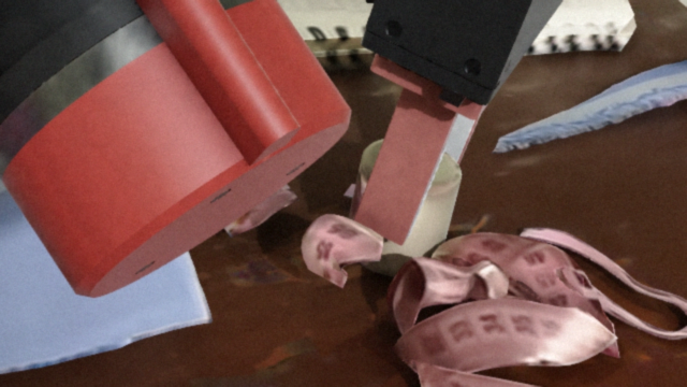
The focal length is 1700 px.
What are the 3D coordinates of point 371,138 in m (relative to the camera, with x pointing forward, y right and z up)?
(0.702, 0.012, 0.023)

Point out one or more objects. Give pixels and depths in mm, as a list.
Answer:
- frayed blue scrap [659,86]: 776 mm
- pink measuring tape [506,303]: 562 mm

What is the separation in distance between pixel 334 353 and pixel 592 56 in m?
0.291

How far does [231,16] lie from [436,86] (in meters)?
0.233

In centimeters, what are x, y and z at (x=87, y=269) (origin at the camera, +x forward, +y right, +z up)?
(30.4, -4.6, -1.4)

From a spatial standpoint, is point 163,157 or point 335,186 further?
point 335,186

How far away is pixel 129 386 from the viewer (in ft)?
1.762

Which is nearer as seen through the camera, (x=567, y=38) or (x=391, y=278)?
(x=391, y=278)

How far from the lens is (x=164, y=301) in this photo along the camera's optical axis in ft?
1.714

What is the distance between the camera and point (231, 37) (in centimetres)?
28.6

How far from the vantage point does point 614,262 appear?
0.643 meters

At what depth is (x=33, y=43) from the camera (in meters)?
0.299

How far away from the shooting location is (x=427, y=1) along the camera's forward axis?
50.3 cm

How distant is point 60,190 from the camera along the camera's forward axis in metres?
0.300

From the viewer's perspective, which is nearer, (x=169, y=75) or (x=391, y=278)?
(x=169, y=75)

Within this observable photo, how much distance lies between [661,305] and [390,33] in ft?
0.602

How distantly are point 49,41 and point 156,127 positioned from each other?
24 mm

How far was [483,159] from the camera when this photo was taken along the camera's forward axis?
70.3cm
